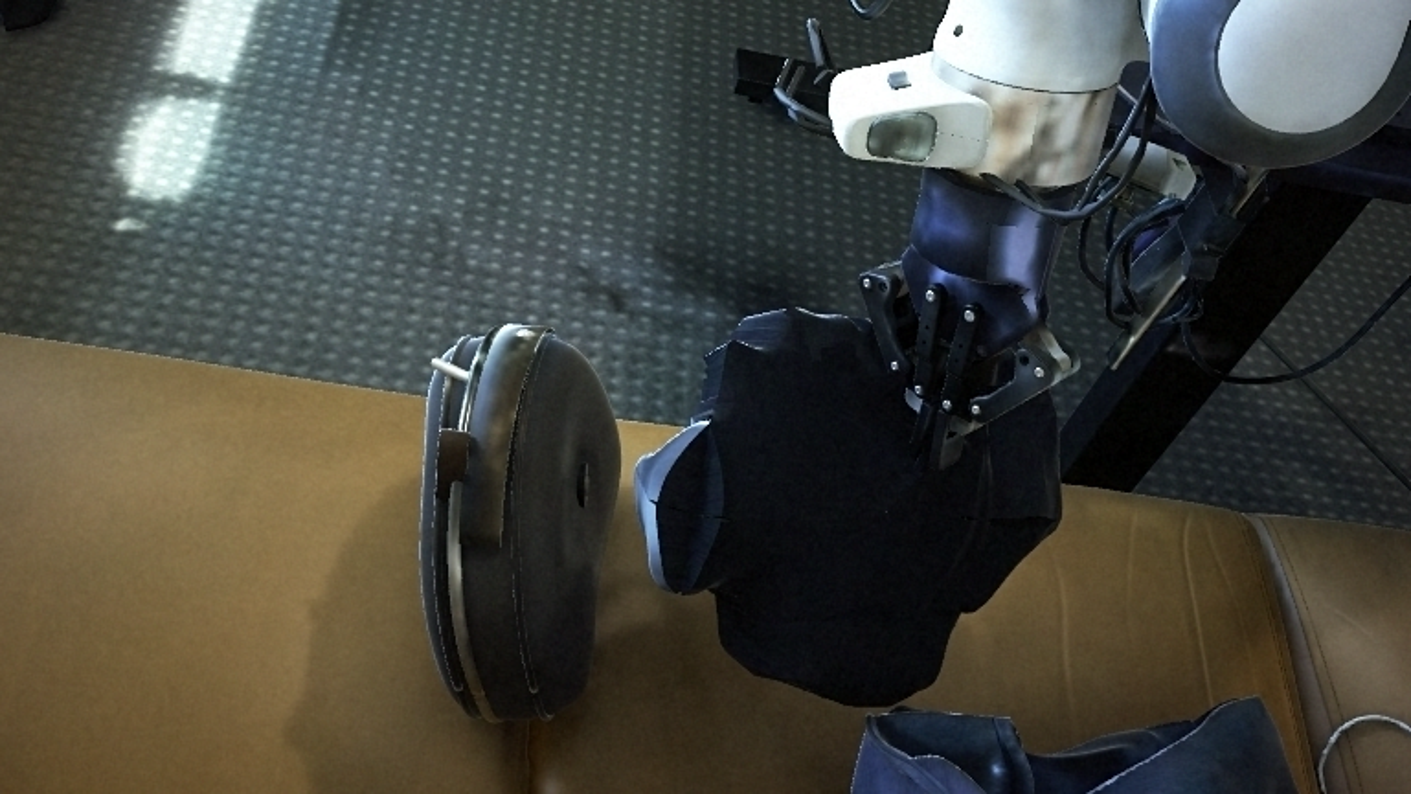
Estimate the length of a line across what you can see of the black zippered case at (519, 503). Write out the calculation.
Real size ≈ 23.0 cm
Edge pixels: (507, 720), (530, 325)
Size in pixels = √((530 - 507)² + (720 - 325)²) = 396 px
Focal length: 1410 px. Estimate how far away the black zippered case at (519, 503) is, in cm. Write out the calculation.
Distance = focal length × real size / size in pixels = 1410 × 23.0 / 396 = 81.9 cm
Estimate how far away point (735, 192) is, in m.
1.931
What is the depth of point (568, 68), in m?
2.014
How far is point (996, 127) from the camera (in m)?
0.639
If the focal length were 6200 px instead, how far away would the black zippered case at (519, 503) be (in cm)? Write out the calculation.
Distance = focal length × real size / size in pixels = 6200 × 23.0 / 396 = 360.1 cm
